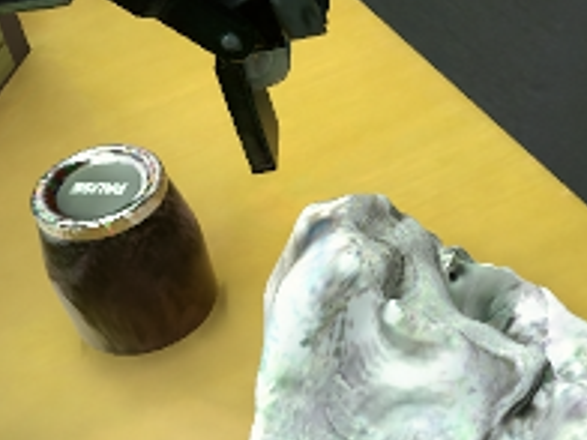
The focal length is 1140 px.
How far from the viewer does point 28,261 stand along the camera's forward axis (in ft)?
1.905

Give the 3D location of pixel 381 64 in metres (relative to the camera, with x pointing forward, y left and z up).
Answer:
(0.653, -0.050, 0.088)

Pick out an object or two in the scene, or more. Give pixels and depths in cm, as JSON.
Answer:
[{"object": "dark brown cylinder", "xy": [112, 240], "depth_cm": 47.9}, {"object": "grey white cloth", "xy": [411, 426], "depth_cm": 40.2}]

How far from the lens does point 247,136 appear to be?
12.36 inches

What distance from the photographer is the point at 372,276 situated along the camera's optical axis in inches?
16.09

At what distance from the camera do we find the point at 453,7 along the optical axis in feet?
6.890

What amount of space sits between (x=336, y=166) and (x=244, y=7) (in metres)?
0.302

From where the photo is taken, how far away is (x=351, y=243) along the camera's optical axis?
0.416 metres

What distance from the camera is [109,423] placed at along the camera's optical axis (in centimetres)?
49.0

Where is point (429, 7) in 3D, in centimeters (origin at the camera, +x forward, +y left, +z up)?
(211.5, -25.1, 39.0)

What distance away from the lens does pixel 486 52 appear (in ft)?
6.477

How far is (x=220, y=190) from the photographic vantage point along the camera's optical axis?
59.5 centimetres
